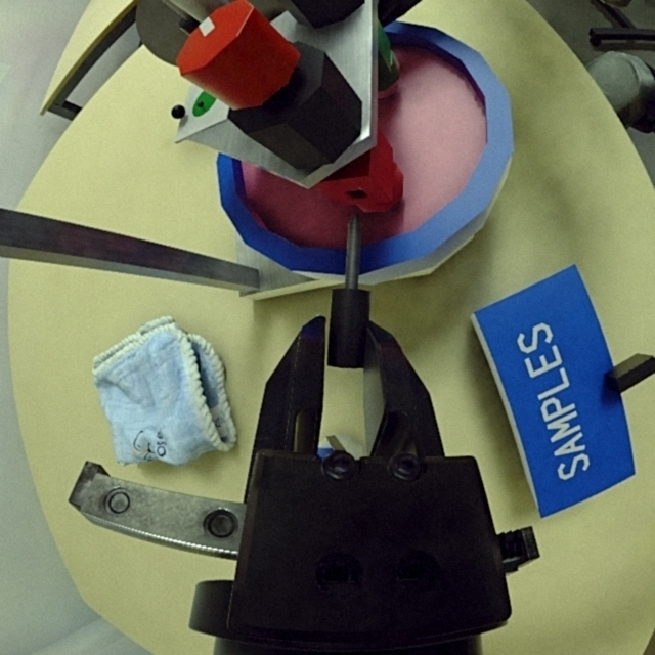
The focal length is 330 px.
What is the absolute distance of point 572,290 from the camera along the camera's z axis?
0.407 ft

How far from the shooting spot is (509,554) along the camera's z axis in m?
0.063

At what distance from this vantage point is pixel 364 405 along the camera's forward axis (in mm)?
106

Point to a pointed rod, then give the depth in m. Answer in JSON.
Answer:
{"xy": [347, 332], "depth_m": 0.112}

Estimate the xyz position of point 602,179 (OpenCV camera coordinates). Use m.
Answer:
(0.187, -0.100, 0.152)

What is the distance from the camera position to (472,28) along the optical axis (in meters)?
0.180

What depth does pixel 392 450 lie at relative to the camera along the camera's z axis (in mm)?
83

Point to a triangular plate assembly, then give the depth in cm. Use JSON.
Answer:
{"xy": [238, 67], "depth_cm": 5.0}

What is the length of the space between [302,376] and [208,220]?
24.7 centimetres

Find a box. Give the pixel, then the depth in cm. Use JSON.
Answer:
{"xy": [575, 384], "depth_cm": 12.3}

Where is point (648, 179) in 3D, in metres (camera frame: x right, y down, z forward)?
(0.226, -0.104, 0.135)

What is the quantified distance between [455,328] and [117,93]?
2.091ft

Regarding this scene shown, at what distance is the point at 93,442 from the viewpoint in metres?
0.373

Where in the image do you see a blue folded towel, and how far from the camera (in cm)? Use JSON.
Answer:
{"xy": [170, 399], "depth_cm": 24.2}

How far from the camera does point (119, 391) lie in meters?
0.276

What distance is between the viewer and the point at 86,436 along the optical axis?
382mm

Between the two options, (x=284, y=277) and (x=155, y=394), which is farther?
(x=155, y=394)

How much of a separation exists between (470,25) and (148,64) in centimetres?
47.6

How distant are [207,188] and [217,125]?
0.191 metres

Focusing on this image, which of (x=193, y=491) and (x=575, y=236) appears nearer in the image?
(x=575, y=236)

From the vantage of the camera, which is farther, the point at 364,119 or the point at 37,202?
the point at 37,202
